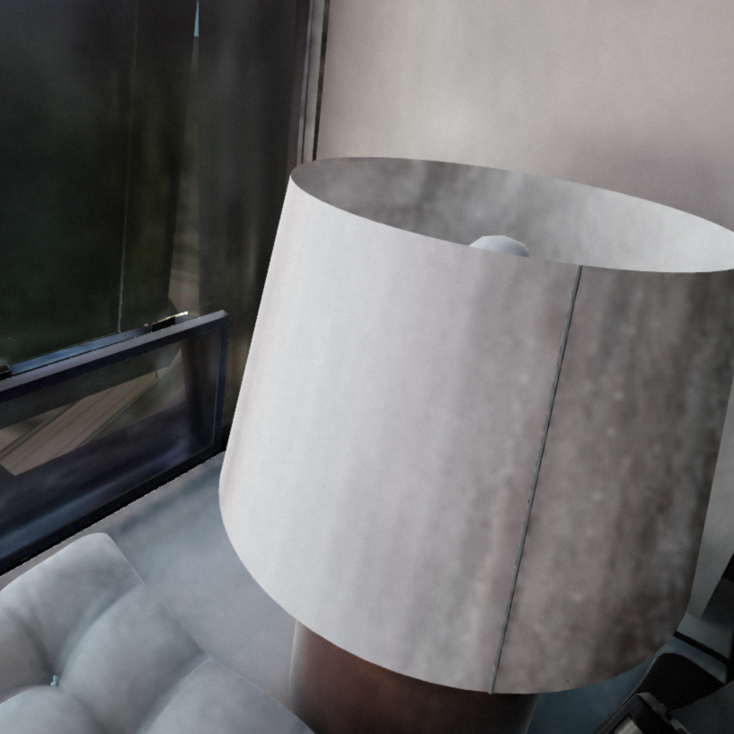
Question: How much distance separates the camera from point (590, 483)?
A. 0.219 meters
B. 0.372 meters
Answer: A

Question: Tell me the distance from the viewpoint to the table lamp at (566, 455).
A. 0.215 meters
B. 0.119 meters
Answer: A

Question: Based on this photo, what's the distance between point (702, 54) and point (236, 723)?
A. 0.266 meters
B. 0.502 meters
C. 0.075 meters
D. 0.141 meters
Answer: B

